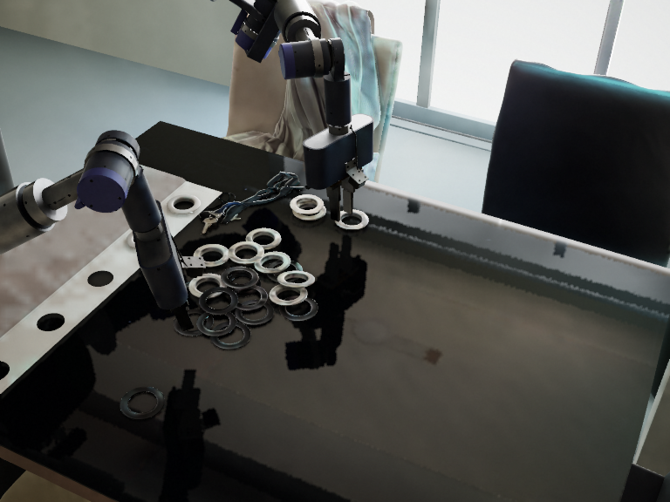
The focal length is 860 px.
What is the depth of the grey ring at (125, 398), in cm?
124.2
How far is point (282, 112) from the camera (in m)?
2.258
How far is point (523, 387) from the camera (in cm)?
133.2
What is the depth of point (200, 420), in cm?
126.7
